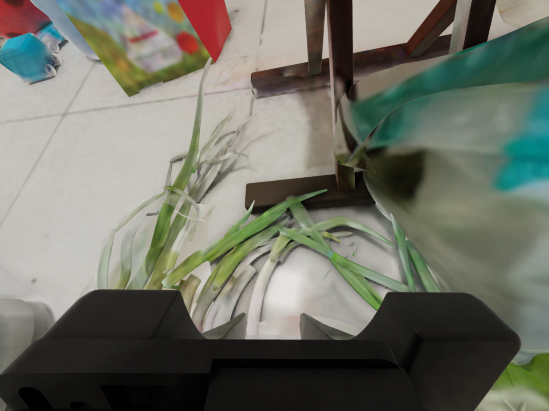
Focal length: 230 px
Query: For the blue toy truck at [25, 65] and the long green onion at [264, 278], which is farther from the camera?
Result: The blue toy truck.
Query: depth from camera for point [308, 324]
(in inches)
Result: 4.7 inches.
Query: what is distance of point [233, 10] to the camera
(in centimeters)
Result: 50.6 centimeters.
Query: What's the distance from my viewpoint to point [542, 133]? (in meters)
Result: 0.105 meters.
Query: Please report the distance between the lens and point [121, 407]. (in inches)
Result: 1.5 inches.
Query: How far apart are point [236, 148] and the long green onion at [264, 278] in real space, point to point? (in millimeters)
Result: 194 millimeters.
